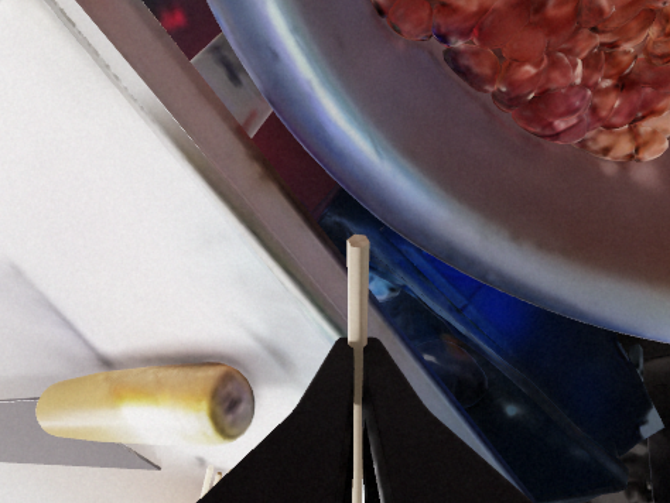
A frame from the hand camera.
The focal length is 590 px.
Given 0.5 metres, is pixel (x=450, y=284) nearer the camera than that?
No.
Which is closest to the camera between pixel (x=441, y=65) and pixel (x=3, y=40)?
Comparing pixel (x=441, y=65) and pixel (x=3, y=40), the smaller distance from the camera belongs to pixel (x=3, y=40).
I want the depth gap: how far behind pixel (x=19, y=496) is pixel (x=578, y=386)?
Taking pixel (x=19, y=496) as the reference, pixel (x=578, y=386) is farther away by 0.187 metres.
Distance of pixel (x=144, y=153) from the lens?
The photo places pixel (x=144, y=153) at a depth of 0.196 metres.
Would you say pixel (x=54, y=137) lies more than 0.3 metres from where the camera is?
No.
